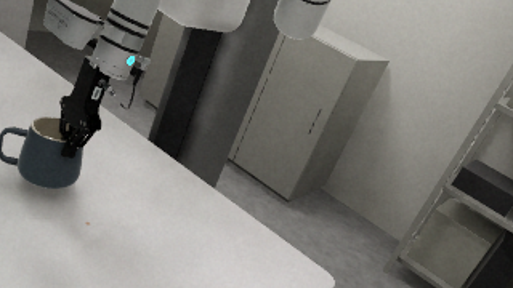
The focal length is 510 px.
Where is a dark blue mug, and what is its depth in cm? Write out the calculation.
Pixel: (42, 160)
Edge pixels: (40, 116), (40, 186)
Span in the image = 186 - 116 = 70 px
True span: about 10.9 cm
Distance = focal length * true span / span in the image = 510 * 10.9 / 70 = 79.4 cm
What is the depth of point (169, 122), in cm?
130.2
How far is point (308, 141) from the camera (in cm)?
259.2
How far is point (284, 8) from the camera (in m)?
0.72
